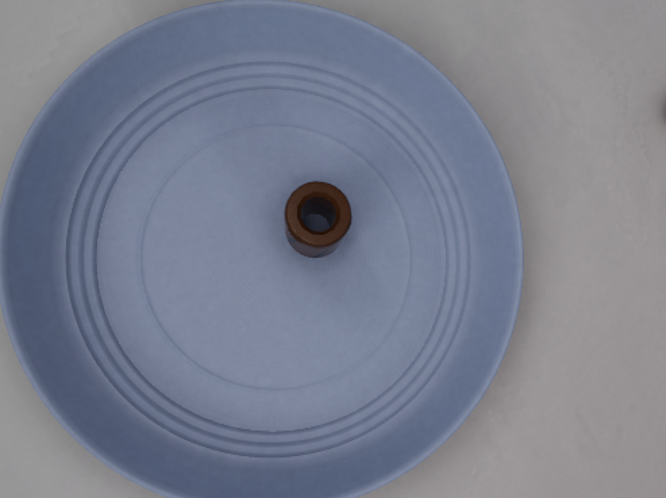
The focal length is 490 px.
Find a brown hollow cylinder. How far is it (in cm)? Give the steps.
Location: (318, 192)
Edges: (283, 219), (352, 219)
Size in pixels = 352 - 283 = 69 px
Actual size ≈ 2.6 cm
Depth = focal length × actual size / size in pixels = 490 × 2.6 / 69 = 18.5 cm
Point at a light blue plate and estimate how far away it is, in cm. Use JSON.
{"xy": [185, 115], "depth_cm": 20.9}
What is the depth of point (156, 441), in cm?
19.0
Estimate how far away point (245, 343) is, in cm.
20.7
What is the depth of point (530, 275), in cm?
23.0
